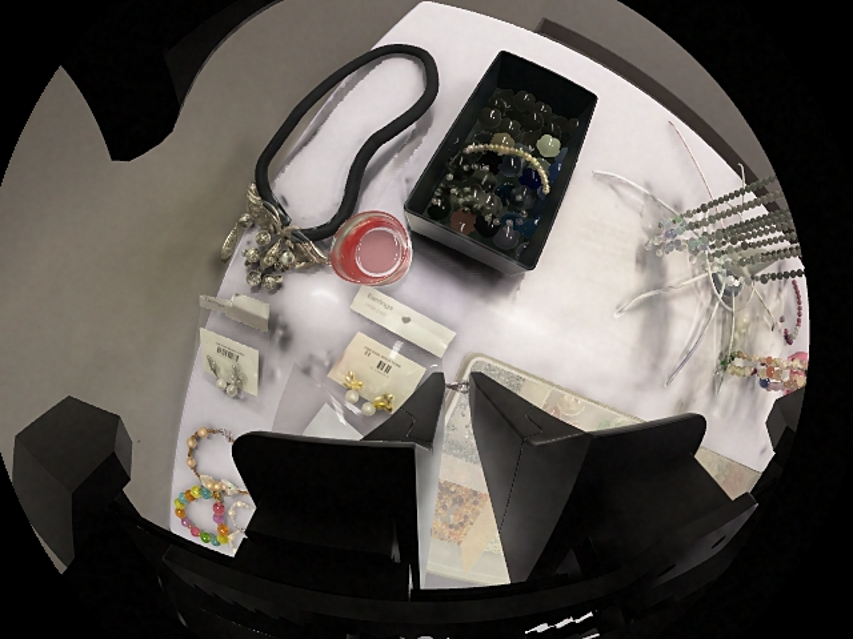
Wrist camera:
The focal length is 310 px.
In the wrist camera image, pointing straight at the peach pearl bracelet seen at x=228, y=493 requires the gripper to move down.
For alignment with the peach pearl bracelet seen at x=228, y=493, the direction of travel is left.
The gripper, to aim squarely at the multicoloured bead bracelet seen at x=204, y=537, must move in the image down.
The Euclidean distance from the gripper fingertips to the black cord necklace seen at x=303, y=250 is 12 cm.
In the pointing direction, the distance still to close between the jaws and the peach pearl bracelet seen at x=228, y=493 is 3 cm.
From the lens, the red clear cup seen at x=383, y=257 is about 18 cm away.
